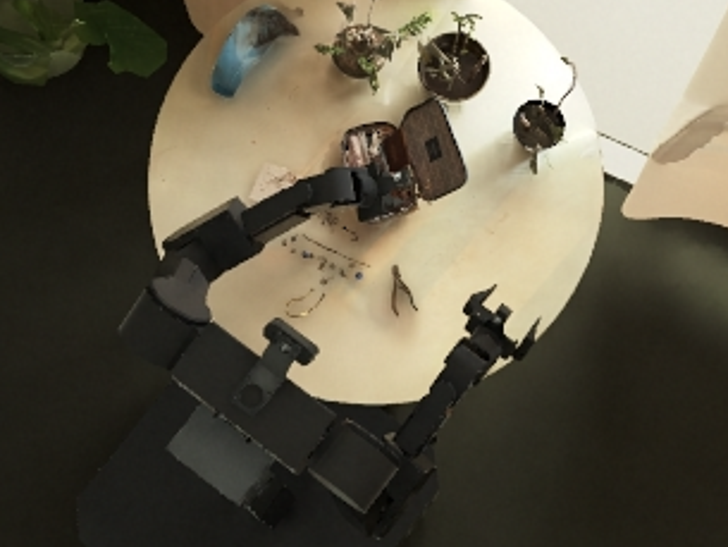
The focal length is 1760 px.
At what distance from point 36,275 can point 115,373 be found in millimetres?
299

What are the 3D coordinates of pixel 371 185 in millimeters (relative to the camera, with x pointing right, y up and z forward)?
(13, 163, 3271)

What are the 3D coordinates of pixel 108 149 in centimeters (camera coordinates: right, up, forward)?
(-60.6, 29.7, 426.0)

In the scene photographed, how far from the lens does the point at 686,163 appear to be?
3.576 m

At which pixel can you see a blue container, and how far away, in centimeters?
(249, 41), 353.7 centimeters

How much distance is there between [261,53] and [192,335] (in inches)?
30.97

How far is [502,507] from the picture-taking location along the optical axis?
407.2cm

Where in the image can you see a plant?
(356, 53)

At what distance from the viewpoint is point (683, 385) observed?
4117mm

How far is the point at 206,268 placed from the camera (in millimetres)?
3322

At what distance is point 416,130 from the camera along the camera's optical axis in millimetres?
3459

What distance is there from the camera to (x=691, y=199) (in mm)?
3879

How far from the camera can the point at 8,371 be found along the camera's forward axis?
13.650ft

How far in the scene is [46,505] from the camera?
13.445ft
